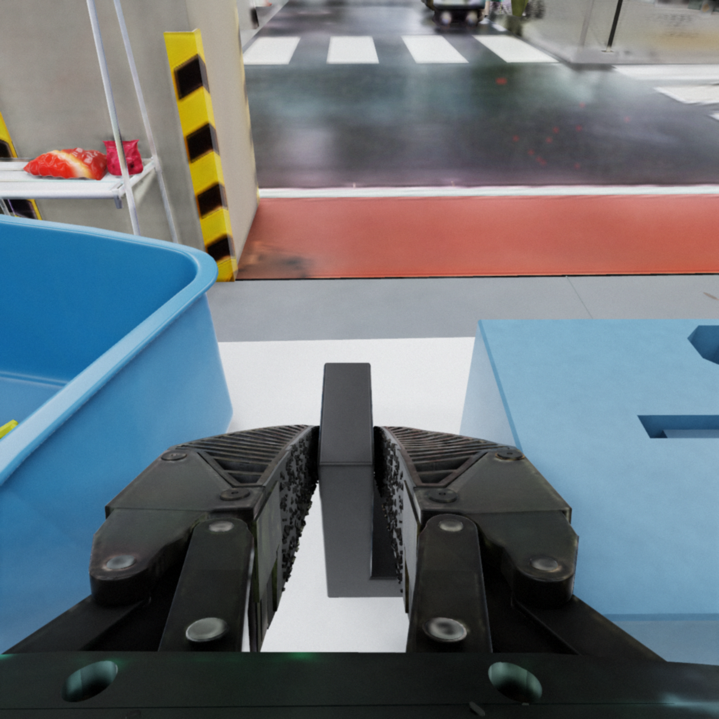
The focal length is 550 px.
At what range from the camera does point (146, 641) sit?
6.3cm

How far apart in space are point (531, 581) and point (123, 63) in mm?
1902

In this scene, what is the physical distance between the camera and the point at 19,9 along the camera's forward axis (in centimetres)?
151.1

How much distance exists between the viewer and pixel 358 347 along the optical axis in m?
0.35

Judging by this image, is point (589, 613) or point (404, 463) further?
point (404, 463)

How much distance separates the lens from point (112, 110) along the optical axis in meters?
1.35

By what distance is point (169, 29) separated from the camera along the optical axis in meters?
1.54

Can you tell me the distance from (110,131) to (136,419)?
180.4 cm

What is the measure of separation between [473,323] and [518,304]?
211mm

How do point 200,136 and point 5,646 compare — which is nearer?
point 5,646

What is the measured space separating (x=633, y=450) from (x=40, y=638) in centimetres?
13.8

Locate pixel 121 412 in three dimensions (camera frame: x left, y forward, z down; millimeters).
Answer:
(89, 205, 20)

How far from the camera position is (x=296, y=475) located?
126 mm

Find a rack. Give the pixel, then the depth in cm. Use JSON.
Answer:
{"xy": [83, 188], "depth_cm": 150.9}

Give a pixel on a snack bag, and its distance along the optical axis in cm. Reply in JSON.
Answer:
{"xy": [85, 163], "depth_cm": 154.4}

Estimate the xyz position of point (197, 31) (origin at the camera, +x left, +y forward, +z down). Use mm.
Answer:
(466, 1576, -943)

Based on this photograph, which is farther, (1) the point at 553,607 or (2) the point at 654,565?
(2) the point at 654,565

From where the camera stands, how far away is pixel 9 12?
1.51 metres

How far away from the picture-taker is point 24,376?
317 millimetres
